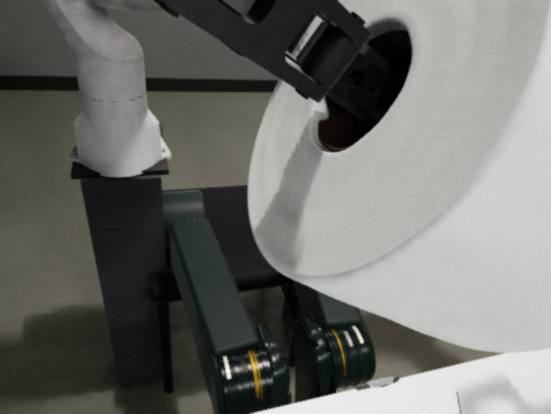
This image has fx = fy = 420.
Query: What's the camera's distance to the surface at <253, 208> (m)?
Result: 0.167
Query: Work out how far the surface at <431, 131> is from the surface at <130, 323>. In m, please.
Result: 1.031
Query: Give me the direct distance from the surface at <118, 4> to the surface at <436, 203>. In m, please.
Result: 0.681
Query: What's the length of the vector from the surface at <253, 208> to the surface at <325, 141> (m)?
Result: 0.039
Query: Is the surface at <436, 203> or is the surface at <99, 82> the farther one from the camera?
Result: surface at <99, 82>
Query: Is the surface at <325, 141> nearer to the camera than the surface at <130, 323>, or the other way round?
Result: surface at <325, 141>
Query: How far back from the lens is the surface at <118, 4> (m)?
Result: 0.640
